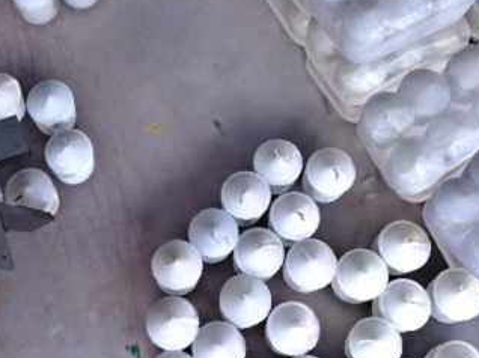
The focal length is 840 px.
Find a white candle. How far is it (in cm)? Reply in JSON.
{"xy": [167, 328], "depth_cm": 60.1}
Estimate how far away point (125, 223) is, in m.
0.678
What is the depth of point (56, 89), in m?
0.673
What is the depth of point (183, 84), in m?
0.717
